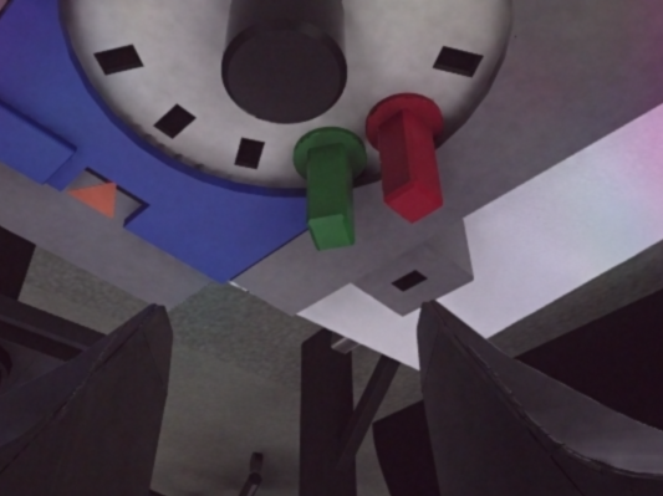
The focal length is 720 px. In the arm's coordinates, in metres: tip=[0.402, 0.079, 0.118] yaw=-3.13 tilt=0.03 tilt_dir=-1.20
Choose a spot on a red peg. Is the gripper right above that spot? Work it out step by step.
Red peg: pixel (412, 188)
Going straight down, the gripper lands at: (297, 78)
Error right in the picture ≈ 0.034 m
Error up in the picture ≈ -0.031 m
Picture right, in the arm's axes = (cos(yaw), sin(yaw)) = (cos(-3.13), sin(-3.13)) = (-1.000, -0.012)
Picture up, in the arm's axes = (-sin(yaw), cos(yaw)) = (0.012, -1.000)
Move = error right × picture right + error up × picture up = 0.034 × (-1.000, -0.012) + (-0.031) × (0.012, -1.000) = (-0.034, 0.031) m
Target = tip + move = (0.402, 0.079) + (-0.034, 0.031) = (0.368, 0.110) m
Distance to move = √((-0.034)² + 0.031²) = 0.046 m
Lined up (within 0.02 m)? 0.046 ≥ 0.02, so no
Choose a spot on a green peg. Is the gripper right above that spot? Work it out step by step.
Green peg: pixel (333, 216)
Going straight down, the gripper lands at: (297, 78)
Error right in the picture ≈ 0.010 m
Error up in the picture ≈ -0.045 m
Picture right, in the arm's axes = (cos(yaw), sin(yaw)) = (cos(-3.13), sin(-3.13)) = (-1.000, -0.012)
Picture up, in the arm's axes = (-sin(yaw), cos(yaw)) = (0.012, -1.000)
Move = error right × picture right + error up × picture up = 0.010 × (-1.000, -0.012) + (-0.045) × (0.012, -1.000) = (-0.011, 0.045) m
Target = tip + move = (0.402, 0.079) + (-0.011, 0.045) = (0.391, 0.124) m
Distance to move = √((-0.011)² + 0.045²) = 0.046 m
Lined up (within 0.02 m)? 0.046 ≥ 0.02, so no
